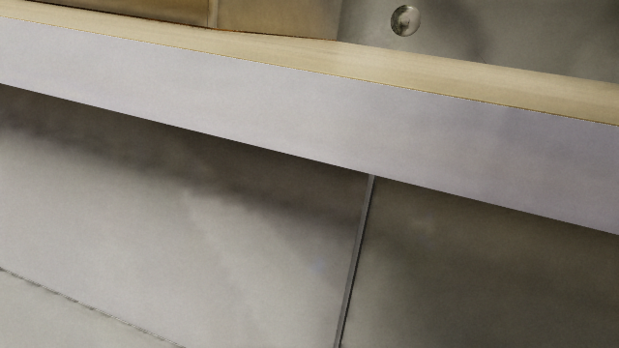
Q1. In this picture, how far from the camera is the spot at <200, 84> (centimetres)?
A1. 13.1 cm

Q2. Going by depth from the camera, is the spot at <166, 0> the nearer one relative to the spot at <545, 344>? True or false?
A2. false

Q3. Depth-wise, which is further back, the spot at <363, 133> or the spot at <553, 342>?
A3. the spot at <553, 342>

